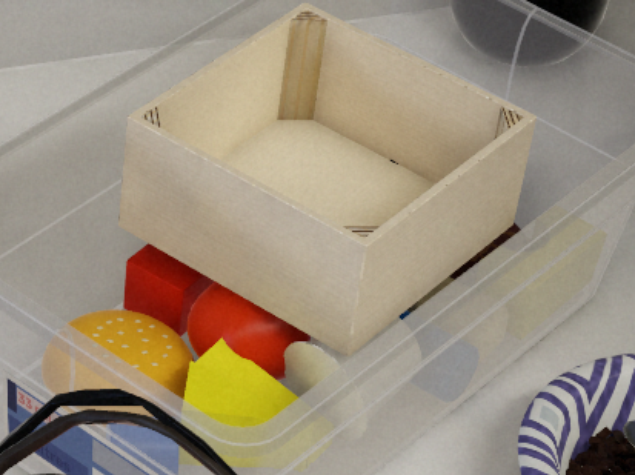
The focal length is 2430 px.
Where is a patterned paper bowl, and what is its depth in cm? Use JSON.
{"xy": [560, 429], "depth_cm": 104.7}
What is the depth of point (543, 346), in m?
1.141
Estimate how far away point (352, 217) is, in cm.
112.0
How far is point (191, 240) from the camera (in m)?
1.082
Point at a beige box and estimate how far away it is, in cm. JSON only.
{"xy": [269, 209], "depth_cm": 103.8}
